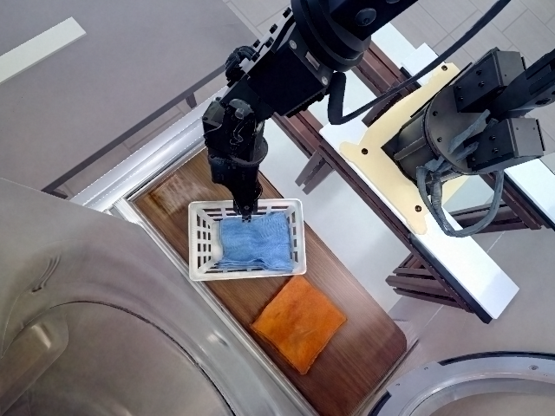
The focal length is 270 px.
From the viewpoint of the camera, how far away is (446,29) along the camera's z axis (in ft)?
5.39

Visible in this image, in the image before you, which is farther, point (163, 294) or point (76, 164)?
point (76, 164)

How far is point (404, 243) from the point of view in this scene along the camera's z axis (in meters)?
0.39

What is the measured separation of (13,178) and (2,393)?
0.50 m

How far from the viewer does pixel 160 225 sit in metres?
0.40

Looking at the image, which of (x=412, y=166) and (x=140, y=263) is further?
(x=412, y=166)

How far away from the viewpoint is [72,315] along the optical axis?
0.665ft

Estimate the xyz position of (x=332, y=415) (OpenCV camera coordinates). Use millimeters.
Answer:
(77, 289, 382)

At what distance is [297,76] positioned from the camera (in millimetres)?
131

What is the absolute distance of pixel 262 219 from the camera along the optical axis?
0.40 metres

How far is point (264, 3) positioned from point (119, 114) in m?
1.37

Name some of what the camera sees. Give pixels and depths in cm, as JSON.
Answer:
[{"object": "orange cloth", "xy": [305, 322], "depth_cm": 38.1}, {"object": "washing machine", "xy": [119, 255], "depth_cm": 22.1}, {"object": "blue cloth", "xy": [255, 243], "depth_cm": 40.1}, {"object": "basket", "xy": [198, 276], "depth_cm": 34.2}]

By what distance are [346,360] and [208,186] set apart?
0.33m

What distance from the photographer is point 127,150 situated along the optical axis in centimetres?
127.3

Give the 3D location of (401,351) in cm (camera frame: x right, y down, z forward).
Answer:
(18.6, 21.4, 41.0)

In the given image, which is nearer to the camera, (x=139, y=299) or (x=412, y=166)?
(x=139, y=299)

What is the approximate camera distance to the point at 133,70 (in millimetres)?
572

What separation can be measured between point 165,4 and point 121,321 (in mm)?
672
